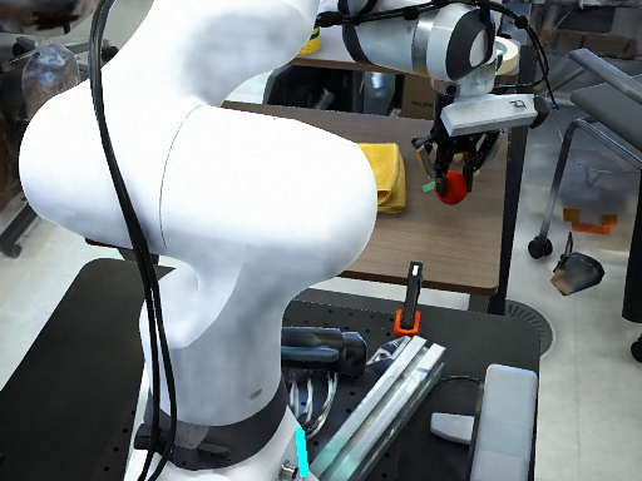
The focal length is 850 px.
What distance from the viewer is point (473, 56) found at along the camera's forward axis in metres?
1.04

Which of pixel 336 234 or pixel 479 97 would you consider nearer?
pixel 336 234

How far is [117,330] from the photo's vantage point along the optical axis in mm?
1034

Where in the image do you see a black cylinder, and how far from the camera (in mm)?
(331, 347), 929 mm

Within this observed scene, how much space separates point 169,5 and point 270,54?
0.248 feet

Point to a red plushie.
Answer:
(455,192)

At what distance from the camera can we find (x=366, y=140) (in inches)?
58.98

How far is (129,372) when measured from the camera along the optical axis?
3.213 ft

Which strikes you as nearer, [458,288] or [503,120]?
[503,120]

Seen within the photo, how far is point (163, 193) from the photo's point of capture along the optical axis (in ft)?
1.78

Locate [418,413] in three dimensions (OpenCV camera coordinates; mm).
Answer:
(106, 190, 929)

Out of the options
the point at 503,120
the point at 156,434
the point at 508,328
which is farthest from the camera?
the point at 503,120

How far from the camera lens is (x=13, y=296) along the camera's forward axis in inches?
87.74

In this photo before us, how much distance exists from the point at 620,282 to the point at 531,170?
1.823 ft

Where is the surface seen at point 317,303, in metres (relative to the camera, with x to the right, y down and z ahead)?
(-0.004, 0.079, 1.054)

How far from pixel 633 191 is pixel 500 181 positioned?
1390 millimetres

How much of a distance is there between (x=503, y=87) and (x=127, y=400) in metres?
0.67

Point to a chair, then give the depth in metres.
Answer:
(620, 107), 2.044 metres

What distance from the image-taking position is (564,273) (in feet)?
2.61

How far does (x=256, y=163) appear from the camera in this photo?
530mm
